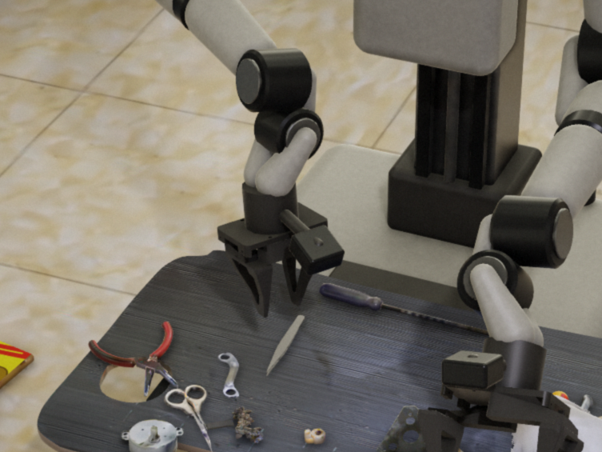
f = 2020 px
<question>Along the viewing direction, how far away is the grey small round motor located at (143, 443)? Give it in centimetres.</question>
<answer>202 cm</answer>
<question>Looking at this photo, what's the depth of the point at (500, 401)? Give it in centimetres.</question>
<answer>176 cm</answer>
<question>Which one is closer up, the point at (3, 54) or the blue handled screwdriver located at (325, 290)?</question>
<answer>the blue handled screwdriver located at (325, 290)</answer>
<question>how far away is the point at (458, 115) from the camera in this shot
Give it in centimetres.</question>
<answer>237 cm</answer>
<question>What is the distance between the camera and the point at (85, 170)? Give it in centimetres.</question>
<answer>299 cm</answer>
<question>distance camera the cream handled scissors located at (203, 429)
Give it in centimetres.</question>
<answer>207 cm</answer>
